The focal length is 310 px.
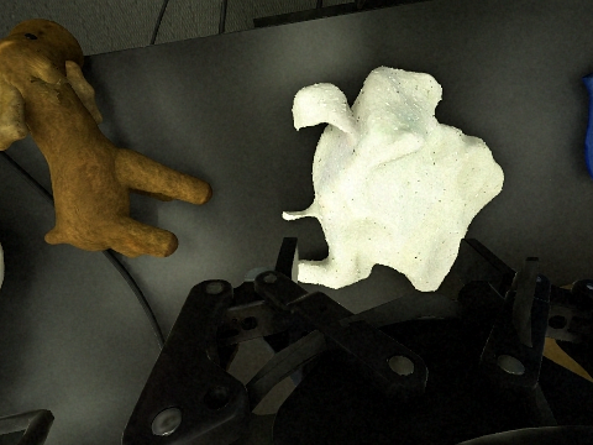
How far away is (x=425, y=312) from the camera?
0.086 metres

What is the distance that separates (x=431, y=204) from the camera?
0.926ft

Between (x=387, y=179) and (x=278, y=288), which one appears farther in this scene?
(x=387, y=179)

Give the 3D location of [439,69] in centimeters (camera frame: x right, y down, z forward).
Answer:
(13.9, -14.7, 28.2)

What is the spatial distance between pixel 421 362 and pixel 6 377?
600 mm

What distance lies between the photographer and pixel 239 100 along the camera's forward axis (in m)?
0.308

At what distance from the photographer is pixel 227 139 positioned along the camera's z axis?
1.055 ft

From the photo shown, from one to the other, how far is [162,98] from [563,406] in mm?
352

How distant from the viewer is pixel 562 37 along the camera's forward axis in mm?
263

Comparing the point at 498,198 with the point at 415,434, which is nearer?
the point at 415,434

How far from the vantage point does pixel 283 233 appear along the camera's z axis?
354 millimetres

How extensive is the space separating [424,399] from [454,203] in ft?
0.861

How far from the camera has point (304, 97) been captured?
0.857ft

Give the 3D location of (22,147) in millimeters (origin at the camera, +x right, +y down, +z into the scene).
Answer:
(-275, -76, 341)

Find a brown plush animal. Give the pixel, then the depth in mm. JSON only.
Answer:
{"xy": [31, 57], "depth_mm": 245}

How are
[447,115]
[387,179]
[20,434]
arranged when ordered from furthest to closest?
[20,434], [447,115], [387,179]

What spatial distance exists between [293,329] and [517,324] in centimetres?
6.3

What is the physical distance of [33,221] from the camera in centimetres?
37.1
